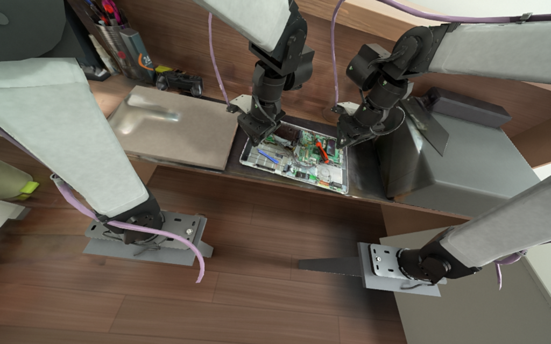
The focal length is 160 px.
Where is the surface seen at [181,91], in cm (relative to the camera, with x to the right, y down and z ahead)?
(-34.8, -29.6, 59.6)

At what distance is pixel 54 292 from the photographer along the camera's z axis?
0.810m

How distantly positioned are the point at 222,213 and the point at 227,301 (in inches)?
19.86

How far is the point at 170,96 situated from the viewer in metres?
0.543

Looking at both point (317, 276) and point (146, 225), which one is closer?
point (146, 225)

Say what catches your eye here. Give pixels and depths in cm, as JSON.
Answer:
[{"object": "tall box", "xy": [141, 59], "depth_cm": 50.5}, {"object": "small white glue bottle", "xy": [103, 58], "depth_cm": 52.7}, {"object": "black game controller", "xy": [174, 79], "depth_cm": 55.2}]

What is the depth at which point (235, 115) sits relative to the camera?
55.1 centimetres

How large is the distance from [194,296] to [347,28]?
1382 mm

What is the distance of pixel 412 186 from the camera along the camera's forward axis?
0.452 m

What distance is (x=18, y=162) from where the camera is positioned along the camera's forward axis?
105.4 centimetres

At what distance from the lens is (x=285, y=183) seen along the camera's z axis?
1.616 feet

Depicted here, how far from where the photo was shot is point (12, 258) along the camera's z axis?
839mm

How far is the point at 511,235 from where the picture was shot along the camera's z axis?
0.228 meters

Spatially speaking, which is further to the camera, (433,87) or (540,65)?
(433,87)

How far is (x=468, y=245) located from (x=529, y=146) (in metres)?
0.920

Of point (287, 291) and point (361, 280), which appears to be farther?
point (361, 280)

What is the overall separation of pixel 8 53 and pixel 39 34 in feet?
0.052

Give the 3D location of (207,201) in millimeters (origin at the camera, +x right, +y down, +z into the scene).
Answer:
(-489, 214, 1162)
